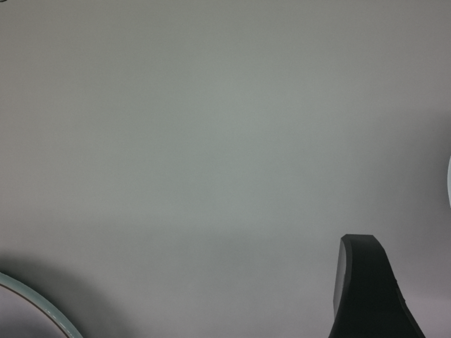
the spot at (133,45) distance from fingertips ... 191 mm
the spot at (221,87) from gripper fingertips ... 163 mm
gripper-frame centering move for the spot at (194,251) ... 69 mm left and 75 mm down
